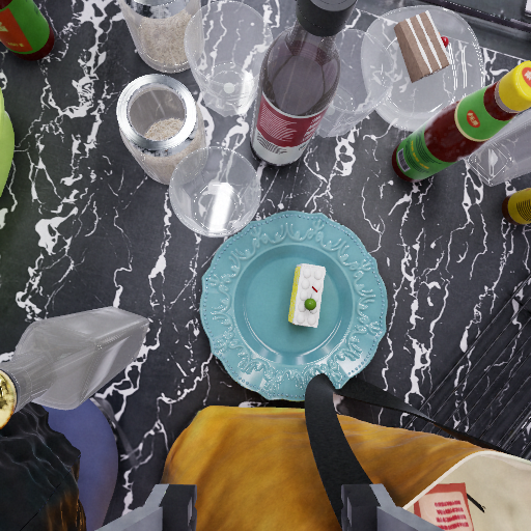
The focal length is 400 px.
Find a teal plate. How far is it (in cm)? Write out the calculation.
Location: (356, 312)
Opposite edges: (207, 335), (380, 275)
Span in pixels = √((380 − 207)² + (335 − 275)²) = 183 px
Actual span ≈ 20.2 cm
Distance from the camera = focal length × actual span / span in pixels = 400 × 20.2 / 183 = 44.2 cm
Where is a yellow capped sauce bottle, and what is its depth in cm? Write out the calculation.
Location: (427, 146)
Opposite edges: (439, 110), (467, 156)
Span in pixels = √((467 − 439)² + (156 − 110)²) = 54 px
Actual span ≈ 5.1 cm
Distance from the camera = focal length × actual span / span in pixels = 400 × 5.1 / 54 = 37.8 cm
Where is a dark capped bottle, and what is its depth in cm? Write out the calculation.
Location: (278, 127)
Opposite edges: (258, 83), (326, 110)
Span in pixels = √((326 − 258)² + (110 − 83)²) = 73 px
Actual span ≈ 5.8 cm
Distance from the camera = focal length × actual span / span in pixels = 400 × 5.8 / 73 = 31.8 cm
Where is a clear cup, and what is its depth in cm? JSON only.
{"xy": [231, 71], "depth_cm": 45.3}
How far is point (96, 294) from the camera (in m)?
0.437
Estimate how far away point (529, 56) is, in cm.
51.0
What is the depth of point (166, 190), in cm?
44.9
